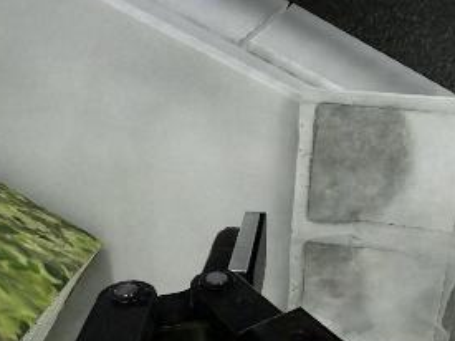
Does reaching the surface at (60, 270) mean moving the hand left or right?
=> Left.
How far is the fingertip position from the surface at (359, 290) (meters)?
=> 0.069 meters.
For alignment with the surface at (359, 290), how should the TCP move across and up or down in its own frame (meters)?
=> 0.004 meters left, then 0.053 meters down.
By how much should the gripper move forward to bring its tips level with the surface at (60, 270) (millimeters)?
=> 18 millimeters.
